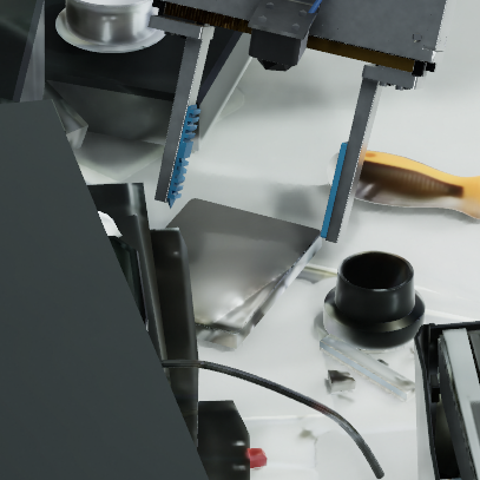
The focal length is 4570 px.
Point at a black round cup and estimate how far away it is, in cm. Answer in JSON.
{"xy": [392, 316], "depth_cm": 214.2}
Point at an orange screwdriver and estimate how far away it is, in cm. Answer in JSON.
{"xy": [381, 172], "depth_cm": 224.3}
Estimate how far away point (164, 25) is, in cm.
218.4
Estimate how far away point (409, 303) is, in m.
2.147
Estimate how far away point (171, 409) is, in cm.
144.7
